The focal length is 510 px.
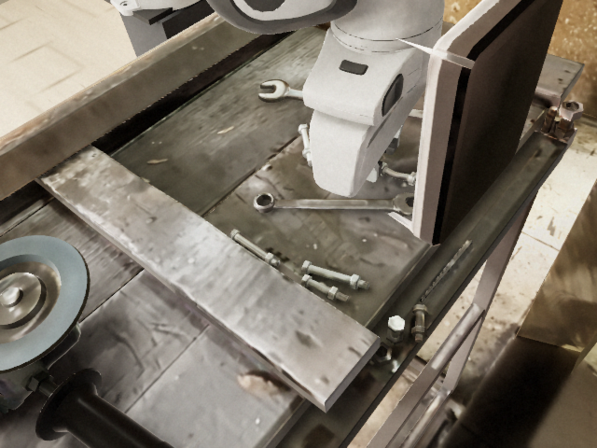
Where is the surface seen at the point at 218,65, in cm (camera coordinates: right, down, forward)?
(-10.9, -21.5, 69.0)

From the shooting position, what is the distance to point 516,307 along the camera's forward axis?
1.37 m

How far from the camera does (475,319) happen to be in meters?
0.88

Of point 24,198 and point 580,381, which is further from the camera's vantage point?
point 580,381

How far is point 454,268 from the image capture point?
47.9cm

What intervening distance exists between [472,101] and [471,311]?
770 millimetres

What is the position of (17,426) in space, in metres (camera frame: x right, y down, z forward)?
(-0.222, 0.159, 0.400)

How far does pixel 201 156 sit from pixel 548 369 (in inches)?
42.72

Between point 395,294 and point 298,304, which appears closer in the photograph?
point 298,304

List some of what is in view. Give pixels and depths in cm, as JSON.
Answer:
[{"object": "upright bolt", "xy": [394, 335], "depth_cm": 43.1}, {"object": "rectangular panel", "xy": [461, 153], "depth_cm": 20.8}]

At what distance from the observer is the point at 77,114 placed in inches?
22.58

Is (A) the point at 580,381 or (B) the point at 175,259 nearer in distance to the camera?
(B) the point at 175,259

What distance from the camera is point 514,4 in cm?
18.3

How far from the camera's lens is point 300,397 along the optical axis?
15.48 inches

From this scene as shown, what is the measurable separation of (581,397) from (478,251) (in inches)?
37.57

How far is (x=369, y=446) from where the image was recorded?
30.24 inches

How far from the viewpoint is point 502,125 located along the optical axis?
235 mm

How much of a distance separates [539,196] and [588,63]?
1.658 ft
